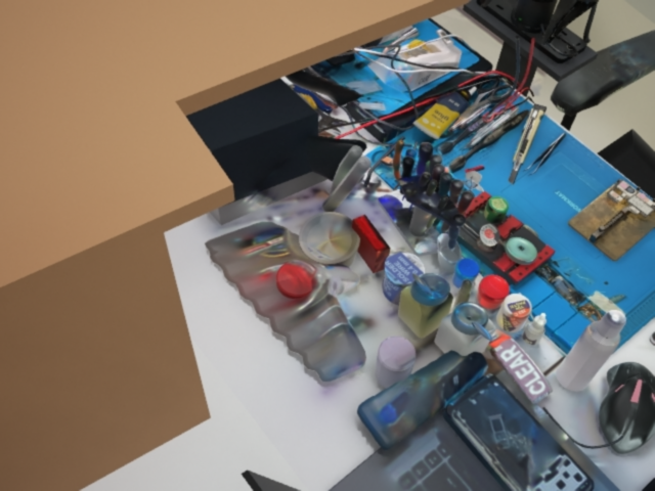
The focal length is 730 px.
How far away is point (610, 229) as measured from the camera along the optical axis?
1.033 metres

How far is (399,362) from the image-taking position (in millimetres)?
847

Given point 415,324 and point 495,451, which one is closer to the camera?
point 495,451

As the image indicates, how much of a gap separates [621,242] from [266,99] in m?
0.526

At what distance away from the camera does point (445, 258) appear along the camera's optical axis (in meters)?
1.000

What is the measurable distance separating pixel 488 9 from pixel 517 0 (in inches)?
2.30

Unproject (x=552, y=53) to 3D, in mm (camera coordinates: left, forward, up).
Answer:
(-367, 1201, 314)

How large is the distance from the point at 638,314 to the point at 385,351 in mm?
358

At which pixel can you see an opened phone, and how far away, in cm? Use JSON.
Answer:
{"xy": [542, 458], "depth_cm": 82.7}

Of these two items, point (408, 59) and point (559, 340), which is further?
point (408, 59)

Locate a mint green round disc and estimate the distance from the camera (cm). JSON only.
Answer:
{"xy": [523, 257], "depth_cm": 96.3}

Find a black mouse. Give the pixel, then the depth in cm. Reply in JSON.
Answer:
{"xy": [630, 419], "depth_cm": 85.2}

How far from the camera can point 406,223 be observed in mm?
1024

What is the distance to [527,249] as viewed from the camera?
97.4cm

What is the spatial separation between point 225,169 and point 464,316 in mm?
348

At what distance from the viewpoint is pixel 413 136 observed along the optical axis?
44.21 inches

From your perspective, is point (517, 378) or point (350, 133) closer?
point (517, 378)

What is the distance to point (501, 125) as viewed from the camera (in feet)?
3.706

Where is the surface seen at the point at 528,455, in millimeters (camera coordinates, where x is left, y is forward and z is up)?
(-227, 828, -237)

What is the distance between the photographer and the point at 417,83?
1.138 meters
